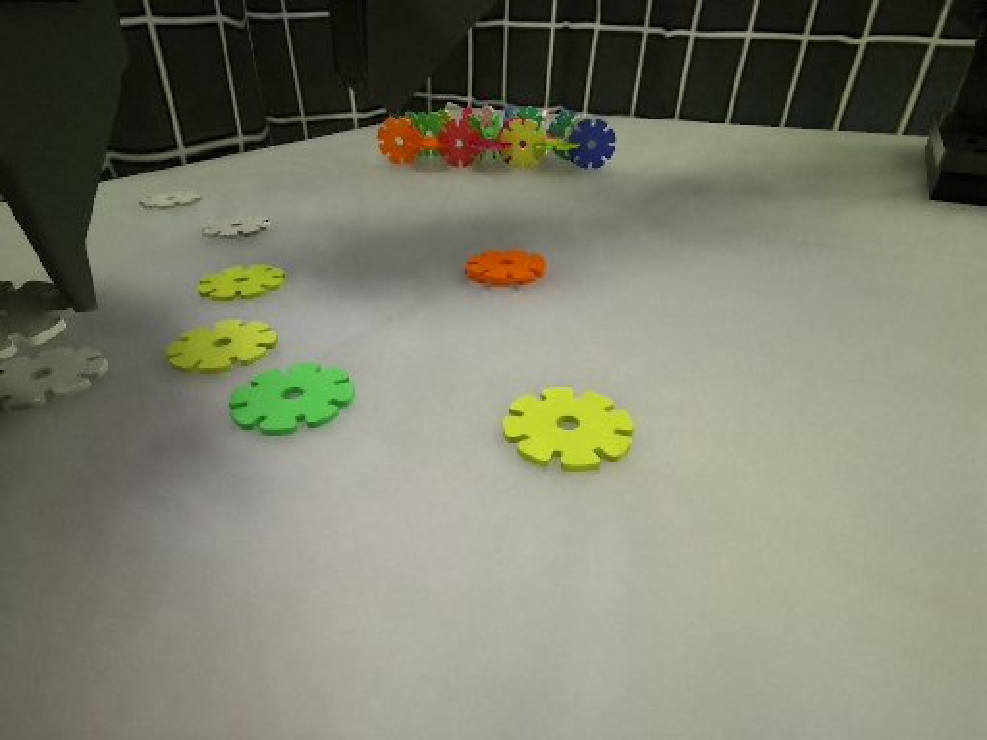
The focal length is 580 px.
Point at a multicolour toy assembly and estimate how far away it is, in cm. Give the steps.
Location: (567, 139)
Edge pixels: (375, 135), (614, 138)
Size in the image = sqrt((614 - 375)^2 + (138 - 135)^2) = 239 px
True size ≈ 16.5 cm
Distance from the camera = focal length * true size / size in the image = 580 * 16.5 / 239 = 40.0 cm
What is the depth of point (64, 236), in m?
0.114
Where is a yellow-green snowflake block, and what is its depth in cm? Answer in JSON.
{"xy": [236, 282], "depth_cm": 22.1}
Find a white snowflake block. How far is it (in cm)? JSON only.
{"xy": [240, 228], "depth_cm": 28.0}
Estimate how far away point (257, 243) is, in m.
0.268
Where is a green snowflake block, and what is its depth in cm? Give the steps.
Location: (268, 397)
Edge pixels: (231, 410), (354, 387)
Size in the image = sqrt((354 - 231)^2 + (410 - 387)^2) = 125 px
True size ≈ 3.1 cm
Distance from the camera = focal length * true size / size in the image = 580 * 3.1 / 125 = 14.4 cm
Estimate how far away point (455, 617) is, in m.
0.098
